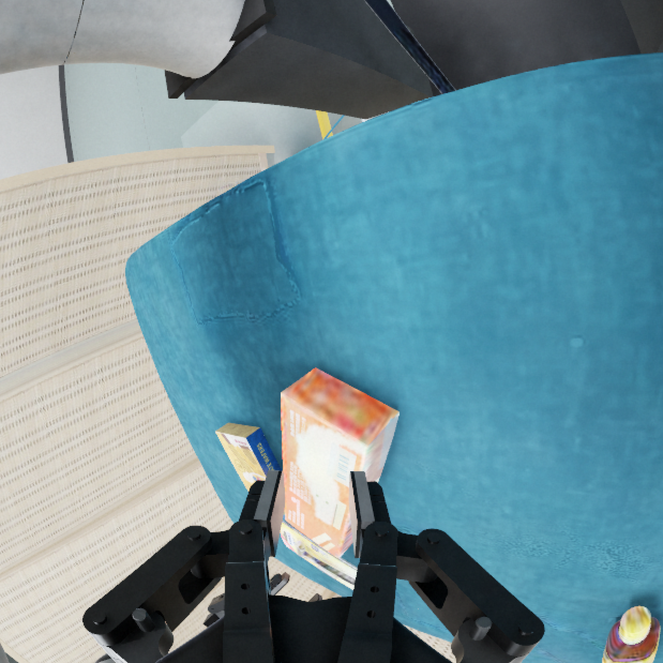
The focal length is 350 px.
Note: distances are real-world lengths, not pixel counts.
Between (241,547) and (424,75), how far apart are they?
0.632 m

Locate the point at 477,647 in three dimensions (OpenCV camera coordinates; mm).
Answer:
(42, 89, 64)

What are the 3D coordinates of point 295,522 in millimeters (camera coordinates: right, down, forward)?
(-45, 238, 388)

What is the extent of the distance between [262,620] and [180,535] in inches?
1.97

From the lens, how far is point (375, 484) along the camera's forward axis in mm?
145

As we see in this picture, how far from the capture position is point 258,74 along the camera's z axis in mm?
293

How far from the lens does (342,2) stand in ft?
0.930

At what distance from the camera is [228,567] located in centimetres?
8.6

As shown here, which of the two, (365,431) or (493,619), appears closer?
(493,619)

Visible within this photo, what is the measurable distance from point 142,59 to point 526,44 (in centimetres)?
75.3

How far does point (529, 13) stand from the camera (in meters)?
0.440

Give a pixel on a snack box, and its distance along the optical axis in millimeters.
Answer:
[236, 437], 440 millimeters

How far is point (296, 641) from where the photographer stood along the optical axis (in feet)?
0.218

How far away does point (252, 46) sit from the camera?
0.757 ft

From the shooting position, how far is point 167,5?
16.3 cm

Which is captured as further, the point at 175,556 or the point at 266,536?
the point at 266,536

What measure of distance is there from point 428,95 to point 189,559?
0.619 metres

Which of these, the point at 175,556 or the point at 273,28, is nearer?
the point at 175,556
